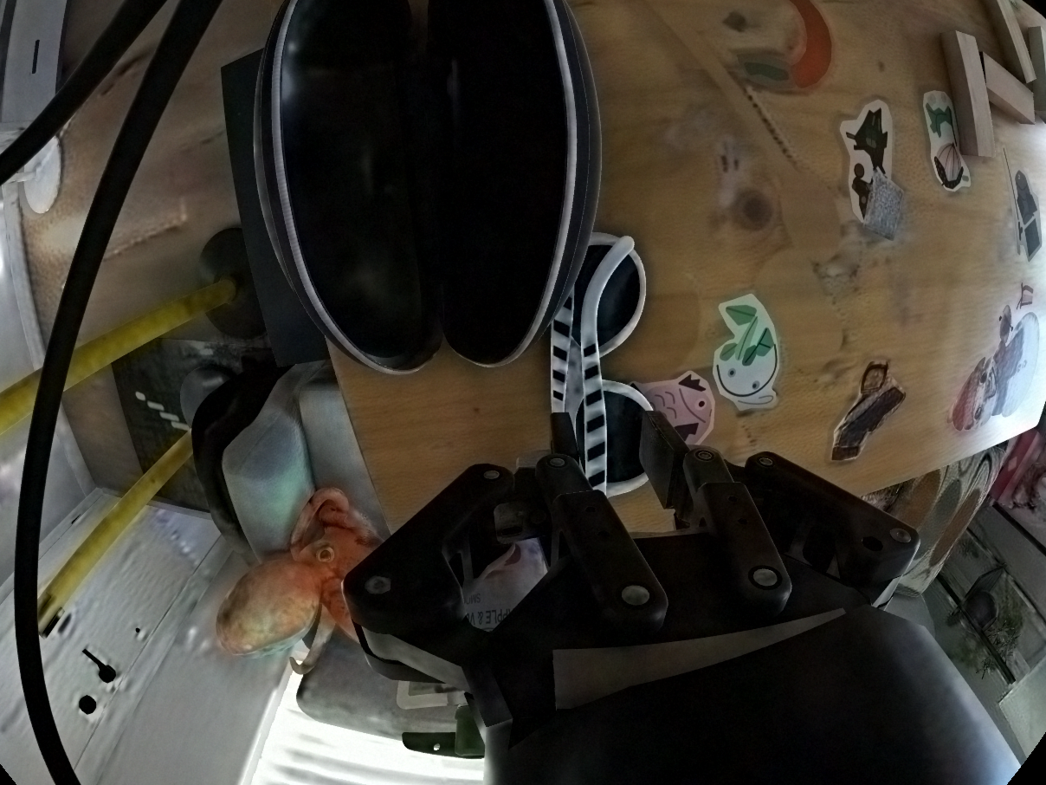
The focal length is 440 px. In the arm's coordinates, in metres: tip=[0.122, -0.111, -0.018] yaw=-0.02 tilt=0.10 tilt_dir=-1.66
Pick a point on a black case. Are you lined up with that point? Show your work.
Black case: pixel (413, 193)
Where the gripper would land: (599, 419)
Offset right in the image: about -0.076 m
Offset up in the image: about 0.090 m
Image right, in the arm's axes = (cos(yaw), sin(yaw)) = (cos(-0.02), sin(-0.02)) = (1.000, -0.020)
Image up, in the arm's axes = (-sin(yaw), cos(yaw)) = (0.020, 1.000)
Move = offset right * image right + offset up * image up = -0.076 * (1.000, -0.020) + 0.090 * (0.020, 1.000) = (-0.074, 0.092) m
New position = tip + move = (0.122, -0.111) + (-0.074, 0.092) = (0.048, -0.019) m
Length of the move = sqrt((-0.074)^2 + 0.092^2) = 0.118 m
Lined up (within 0.02 m)? 0.118 >= 0.02, so no
